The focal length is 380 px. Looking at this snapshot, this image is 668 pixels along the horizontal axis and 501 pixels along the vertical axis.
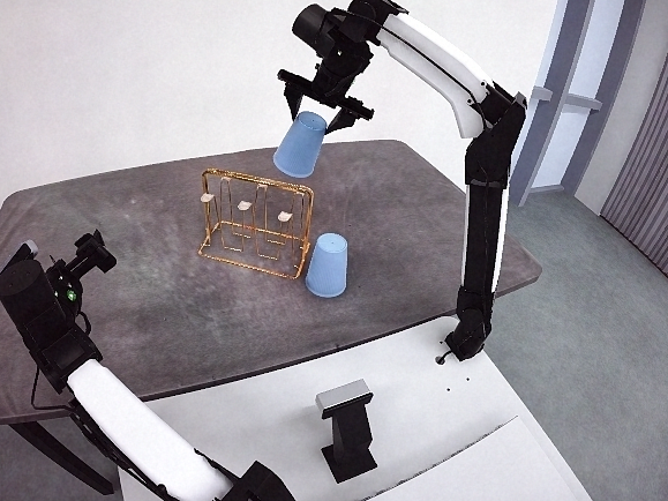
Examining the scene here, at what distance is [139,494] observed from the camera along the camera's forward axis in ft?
1.311

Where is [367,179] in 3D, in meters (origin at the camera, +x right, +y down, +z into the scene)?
(0.101, -0.213, 1.119)

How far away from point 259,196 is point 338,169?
0.961ft

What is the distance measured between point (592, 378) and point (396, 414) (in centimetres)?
158.5

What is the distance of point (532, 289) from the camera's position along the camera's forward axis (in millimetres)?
1978

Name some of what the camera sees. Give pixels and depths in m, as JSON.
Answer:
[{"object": "blue cup", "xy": [321, 268], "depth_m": 0.704}, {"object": "gold wire cup rack", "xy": [248, 204], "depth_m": 0.698}]

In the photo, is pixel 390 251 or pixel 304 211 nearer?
pixel 390 251

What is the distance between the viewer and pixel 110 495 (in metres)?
0.910

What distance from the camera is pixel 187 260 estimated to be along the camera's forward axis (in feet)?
2.504

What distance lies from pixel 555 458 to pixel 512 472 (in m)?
0.124

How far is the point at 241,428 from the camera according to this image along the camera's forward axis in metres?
0.512

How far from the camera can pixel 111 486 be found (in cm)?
92.4

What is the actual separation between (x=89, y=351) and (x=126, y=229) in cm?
59.6

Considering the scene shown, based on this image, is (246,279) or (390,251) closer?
(246,279)

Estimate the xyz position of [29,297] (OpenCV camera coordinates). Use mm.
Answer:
(-301, 48, 287)

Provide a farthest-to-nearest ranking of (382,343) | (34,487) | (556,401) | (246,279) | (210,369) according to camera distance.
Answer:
(556,401)
(34,487)
(246,279)
(382,343)
(210,369)

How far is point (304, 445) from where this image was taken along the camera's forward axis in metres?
0.508

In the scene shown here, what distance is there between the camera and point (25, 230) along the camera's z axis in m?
0.750
